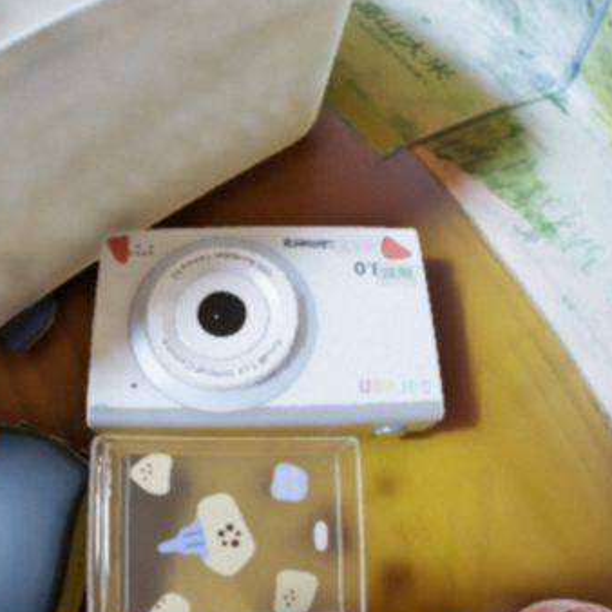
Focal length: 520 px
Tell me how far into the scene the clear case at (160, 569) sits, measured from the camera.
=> 9.8 cm.
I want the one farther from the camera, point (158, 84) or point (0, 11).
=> Point (0, 11).
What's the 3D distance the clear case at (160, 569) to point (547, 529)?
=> 11.4 cm.
